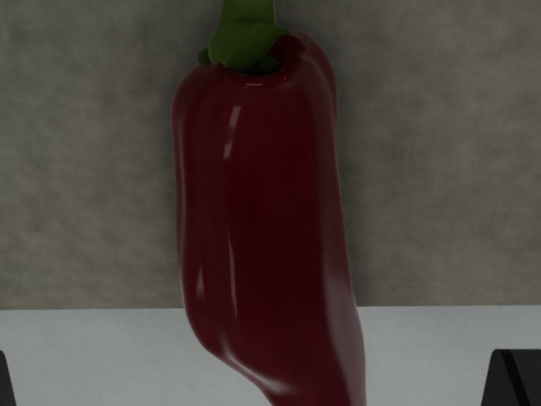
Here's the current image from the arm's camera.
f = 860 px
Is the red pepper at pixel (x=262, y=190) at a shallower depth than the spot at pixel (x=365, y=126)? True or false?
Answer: true
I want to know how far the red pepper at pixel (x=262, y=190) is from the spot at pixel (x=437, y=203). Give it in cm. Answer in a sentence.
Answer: Measured point to point, the red pepper at pixel (x=262, y=190) and the spot at pixel (x=437, y=203) are 6.6 centimetres apart.
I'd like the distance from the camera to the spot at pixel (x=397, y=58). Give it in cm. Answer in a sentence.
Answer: The depth at the spot at pixel (x=397, y=58) is 20.4 centimetres.
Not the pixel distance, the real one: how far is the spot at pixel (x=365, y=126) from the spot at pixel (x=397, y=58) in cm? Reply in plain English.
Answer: Straight-line distance, the spot at pixel (x=365, y=126) to the spot at pixel (x=397, y=58): 1.9 centimetres.
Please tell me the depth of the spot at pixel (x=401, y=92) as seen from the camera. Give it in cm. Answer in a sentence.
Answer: The range from the camera to the spot at pixel (x=401, y=92) is 20.9 centimetres.
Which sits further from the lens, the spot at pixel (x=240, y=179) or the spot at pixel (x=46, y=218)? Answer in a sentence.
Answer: Of the spot at pixel (x=46, y=218) and the spot at pixel (x=240, y=179), the more remote from the camera is the spot at pixel (x=46, y=218).
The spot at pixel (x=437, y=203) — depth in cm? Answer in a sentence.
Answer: The camera sees the spot at pixel (x=437, y=203) at a depth of 22.7 centimetres.
